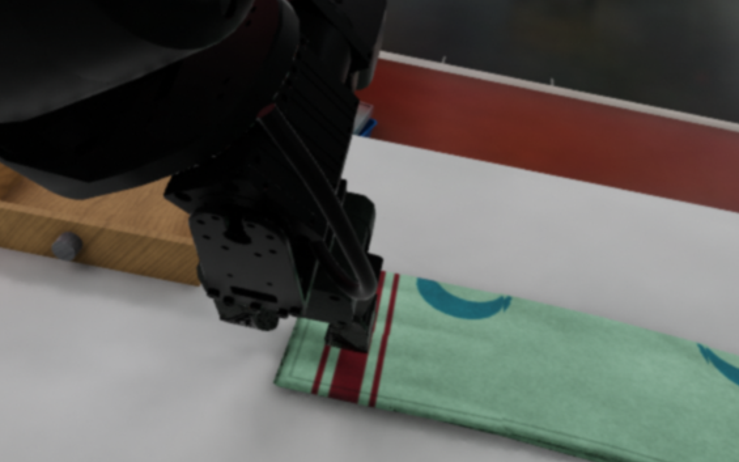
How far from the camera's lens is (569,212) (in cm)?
70.7

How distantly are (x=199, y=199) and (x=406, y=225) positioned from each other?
42.1 centimetres

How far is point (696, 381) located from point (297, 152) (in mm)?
435

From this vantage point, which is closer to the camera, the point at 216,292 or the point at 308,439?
the point at 216,292

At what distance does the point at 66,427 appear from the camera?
0.419m

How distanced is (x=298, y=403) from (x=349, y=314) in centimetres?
13.7

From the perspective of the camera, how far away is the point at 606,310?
585 mm

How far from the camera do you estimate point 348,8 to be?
0.351 meters

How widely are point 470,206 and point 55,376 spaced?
40.3 cm

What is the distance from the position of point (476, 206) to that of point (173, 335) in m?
0.330

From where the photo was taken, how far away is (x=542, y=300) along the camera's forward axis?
0.584 m

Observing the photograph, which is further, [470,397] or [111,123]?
[470,397]

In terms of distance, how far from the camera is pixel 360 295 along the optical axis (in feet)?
0.831

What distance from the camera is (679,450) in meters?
0.460

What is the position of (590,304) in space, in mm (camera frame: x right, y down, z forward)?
(184, 61, 589)

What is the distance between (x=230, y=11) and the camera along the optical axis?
0.189 meters

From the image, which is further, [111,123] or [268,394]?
[268,394]

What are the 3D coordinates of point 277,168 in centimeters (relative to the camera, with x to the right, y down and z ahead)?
(-3.0, -2.1, 22.8)

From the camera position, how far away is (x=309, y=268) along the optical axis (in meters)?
0.300

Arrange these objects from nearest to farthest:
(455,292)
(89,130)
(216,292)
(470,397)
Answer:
(89,130) < (216,292) < (470,397) < (455,292)

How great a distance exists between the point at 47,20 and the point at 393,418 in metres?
0.354

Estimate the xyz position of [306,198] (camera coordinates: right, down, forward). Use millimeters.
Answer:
(-21, -11, 238)

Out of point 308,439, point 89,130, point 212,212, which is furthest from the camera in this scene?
point 308,439
